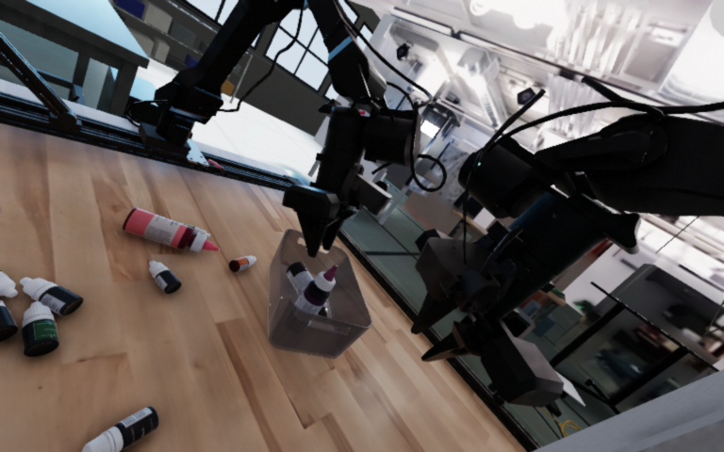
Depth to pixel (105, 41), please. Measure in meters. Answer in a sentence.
Pixel (105, 41) sits about 1.09 meters away.
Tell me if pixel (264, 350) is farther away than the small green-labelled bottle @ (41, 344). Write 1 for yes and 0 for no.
1
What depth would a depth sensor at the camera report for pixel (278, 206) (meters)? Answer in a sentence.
The depth is 0.73 meters.
